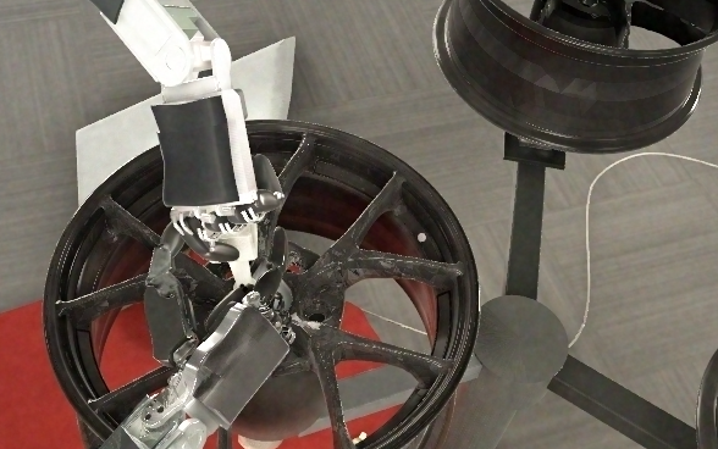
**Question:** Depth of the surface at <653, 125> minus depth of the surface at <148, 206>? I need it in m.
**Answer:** 0.34 metres

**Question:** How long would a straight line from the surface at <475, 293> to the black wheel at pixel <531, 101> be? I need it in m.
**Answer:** 0.48 metres

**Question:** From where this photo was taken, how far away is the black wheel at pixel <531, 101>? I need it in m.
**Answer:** 1.32 metres

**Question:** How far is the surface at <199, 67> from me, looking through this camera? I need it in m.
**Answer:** 0.67 metres

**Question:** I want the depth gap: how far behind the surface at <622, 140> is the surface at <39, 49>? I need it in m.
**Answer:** 1.15 metres

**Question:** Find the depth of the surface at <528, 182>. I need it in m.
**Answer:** 1.52 metres

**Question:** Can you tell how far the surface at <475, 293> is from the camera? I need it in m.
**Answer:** 0.93 metres

